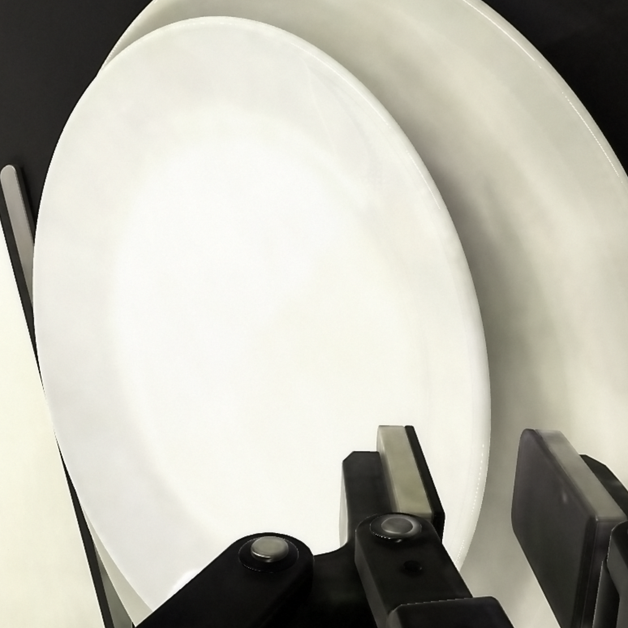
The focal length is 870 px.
<question>Is the surface at [62, 144] at a shallower depth than the surface at [21, 85]? True or false?</question>
<answer>true</answer>
<question>Is the surface at [273, 115] at a shallower depth than the surface at [342, 501]? True or false?</question>
<answer>false</answer>
<question>Is the surface at [445, 526] at a shallower depth than the surface at [206, 476]? True or false?</question>
<answer>true</answer>
<question>What distance separates the surface at [90, 528] from the camera in centimeters? Use a full sentence.</question>
<answer>From the lens, the surface at [90, 528] is about 32.2cm away.</answer>
<question>I want to know how far the surface at [62, 144] is from the surface at [445, 526]. (Unit: centimeters) Use a full sentence.</question>
<answer>The Euclidean distance from the surface at [62, 144] to the surface at [445, 526] measures 17.4cm.</answer>
